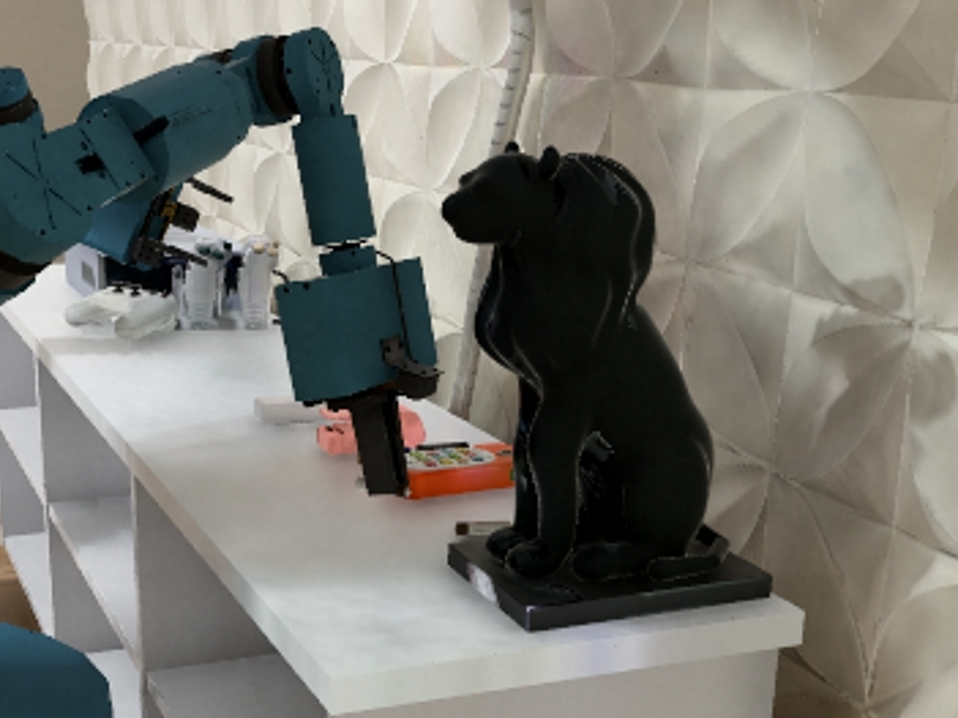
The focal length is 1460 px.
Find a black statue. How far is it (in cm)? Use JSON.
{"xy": [593, 227], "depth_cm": 91.0}
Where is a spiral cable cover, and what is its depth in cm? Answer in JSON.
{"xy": [525, 31], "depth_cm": 138.7}
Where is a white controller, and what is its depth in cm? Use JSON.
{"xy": [107, 304], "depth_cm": 191.0}
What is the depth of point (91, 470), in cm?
201.4
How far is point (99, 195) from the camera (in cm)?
84.6
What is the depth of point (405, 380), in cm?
105.3
